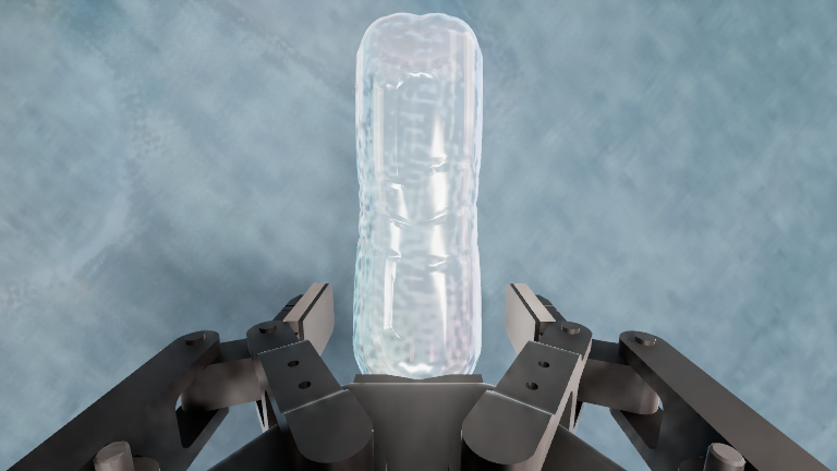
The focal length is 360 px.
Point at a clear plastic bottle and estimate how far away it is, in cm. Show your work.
Location: (422, 215)
Edge pixels: (358, 195), (477, 196)
Size in pixels = √((477 - 358)² + (196 - 195)²) = 119 px
Actual size ≈ 4.6 cm
Distance = focal length × actual size / size in pixels = 360 × 4.6 / 119 = 13.9 cm
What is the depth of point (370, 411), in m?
0.074
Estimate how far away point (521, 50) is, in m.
0.180
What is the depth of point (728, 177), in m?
0.179
